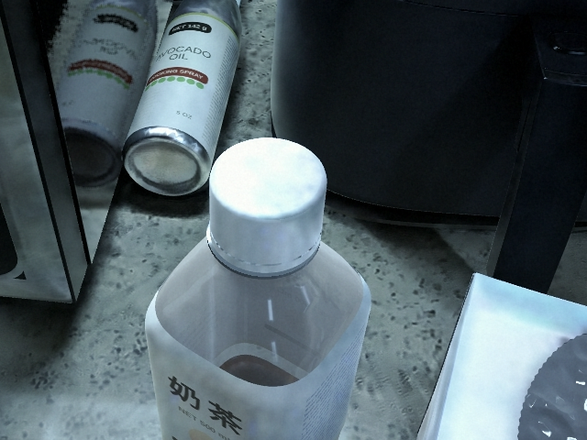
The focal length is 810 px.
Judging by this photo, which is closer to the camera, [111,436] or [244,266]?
[244,266]

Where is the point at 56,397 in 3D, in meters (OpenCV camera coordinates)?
(-0.118, 0.089, 0.400)

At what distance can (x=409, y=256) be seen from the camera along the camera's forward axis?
0.473 meters

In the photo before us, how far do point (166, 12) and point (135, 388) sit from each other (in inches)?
11.16

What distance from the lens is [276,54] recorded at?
485 mm

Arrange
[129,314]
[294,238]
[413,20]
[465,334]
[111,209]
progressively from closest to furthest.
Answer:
[294,238]
[465,334]
[413,20]
[129,314]
[111,209]

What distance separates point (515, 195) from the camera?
375 millimetres

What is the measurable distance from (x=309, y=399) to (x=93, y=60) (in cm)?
22.8

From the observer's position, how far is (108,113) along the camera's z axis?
431 mm

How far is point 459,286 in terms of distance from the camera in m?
0.460

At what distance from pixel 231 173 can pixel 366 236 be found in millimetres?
282

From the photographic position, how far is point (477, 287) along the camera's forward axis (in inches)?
11.73

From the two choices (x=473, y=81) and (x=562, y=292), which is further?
(x=562, y=292)

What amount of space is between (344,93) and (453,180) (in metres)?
0.081

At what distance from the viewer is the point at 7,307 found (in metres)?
0.433

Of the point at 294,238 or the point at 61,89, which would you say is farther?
the point at 61,89

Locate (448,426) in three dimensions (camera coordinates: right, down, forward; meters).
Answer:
(0.050, 0.066, 0.259)

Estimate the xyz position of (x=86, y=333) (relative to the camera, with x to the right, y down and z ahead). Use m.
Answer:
(-0.110, 0.060, 0.425)

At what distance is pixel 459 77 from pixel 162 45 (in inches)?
8.34

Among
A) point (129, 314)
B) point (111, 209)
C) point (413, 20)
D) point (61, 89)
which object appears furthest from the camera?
point (111, 209)

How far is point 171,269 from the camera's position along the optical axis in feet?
1.497

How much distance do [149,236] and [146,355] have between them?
81 mm

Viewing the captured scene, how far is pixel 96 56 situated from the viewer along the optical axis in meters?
0.397
